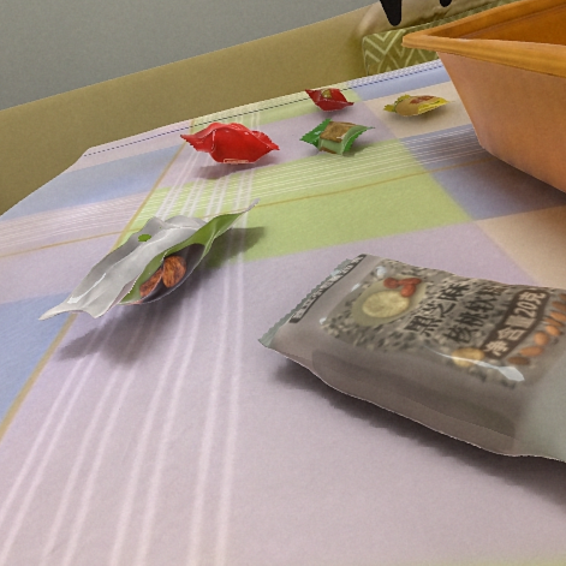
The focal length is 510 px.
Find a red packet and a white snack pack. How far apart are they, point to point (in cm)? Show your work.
Red packet: pixel (234, 137), depth ~ 34.3 cm
White snack pack: pixel (146, 251), depth ~ 19.6 cm
Gap across the image ~ 8.9 cm
Depth gap = 34.3 - 19.6 = 14.7 cm
Straight-line distance = sqrt(gap across the image**2 + depth gap**2) = sqrt(8.9**2 + 14.7**2) = 17.2 cm
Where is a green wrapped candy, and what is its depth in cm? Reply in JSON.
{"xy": [334, 133], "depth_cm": 32.7}
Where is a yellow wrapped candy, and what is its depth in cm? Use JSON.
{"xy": [407, 107], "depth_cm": 35.7}
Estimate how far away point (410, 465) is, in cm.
11.0
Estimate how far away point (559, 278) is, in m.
0.154
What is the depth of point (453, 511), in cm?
9.8
